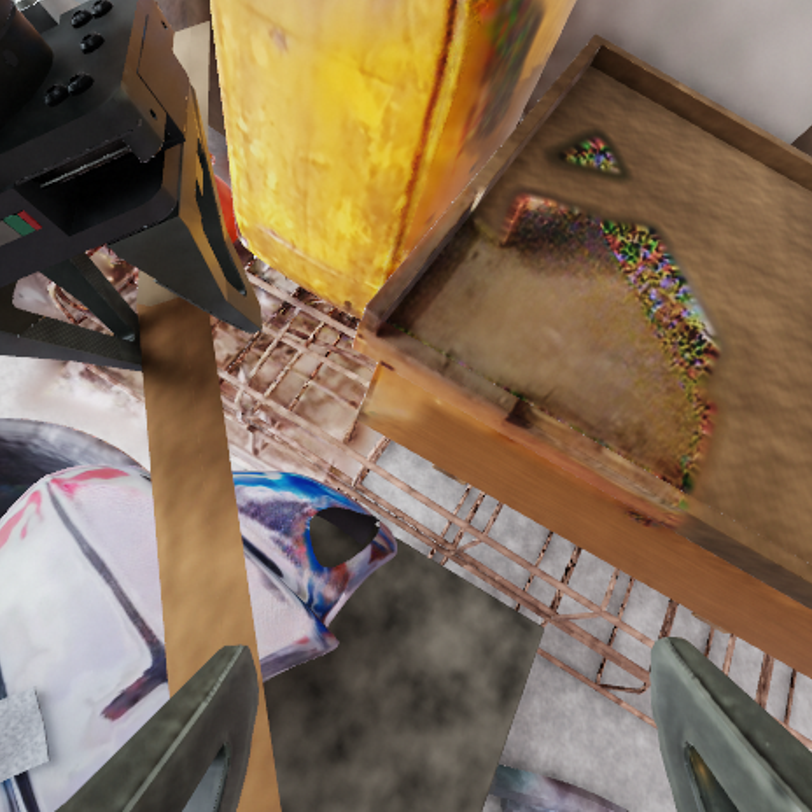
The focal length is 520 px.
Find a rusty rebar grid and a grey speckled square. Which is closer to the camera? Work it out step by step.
Rusty rebar grid: at (511, 592), depth ≈ 60.9 cm
Grey speckled square: at (7, 756), depth ≈ 28.5 cm
Comparison: 28.5 < 60.9
Closer to the camera: grey speckled square
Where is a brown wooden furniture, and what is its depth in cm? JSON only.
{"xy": [742, 319], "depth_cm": 39.2}
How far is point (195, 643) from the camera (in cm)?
15.8
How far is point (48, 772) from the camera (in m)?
0.289
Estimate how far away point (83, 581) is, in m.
0.326
